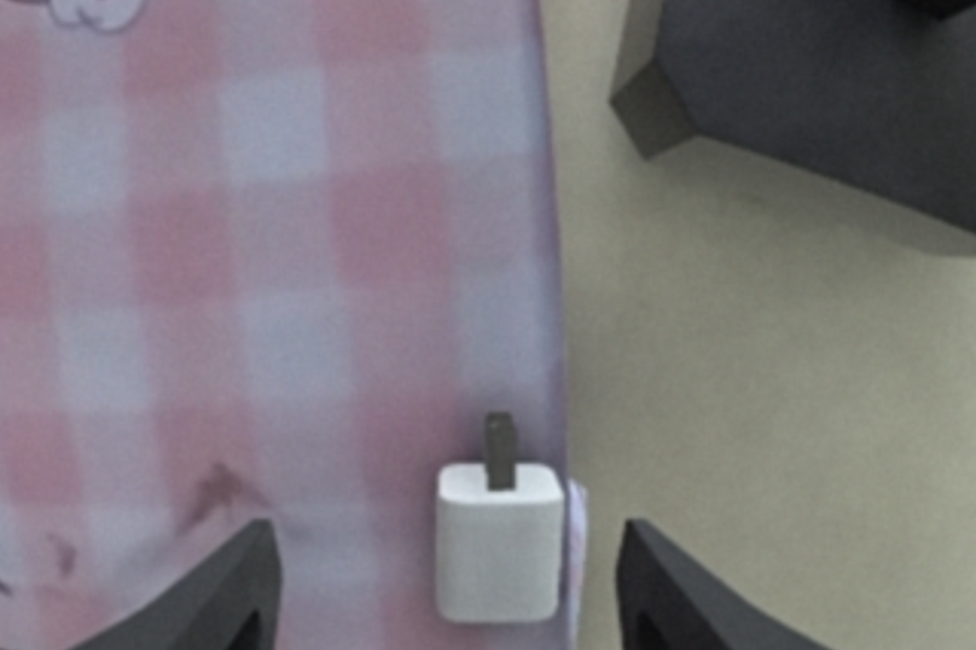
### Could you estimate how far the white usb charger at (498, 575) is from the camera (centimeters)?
~13.1 centimeters

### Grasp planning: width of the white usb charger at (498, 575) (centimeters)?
~2.6 centimeters

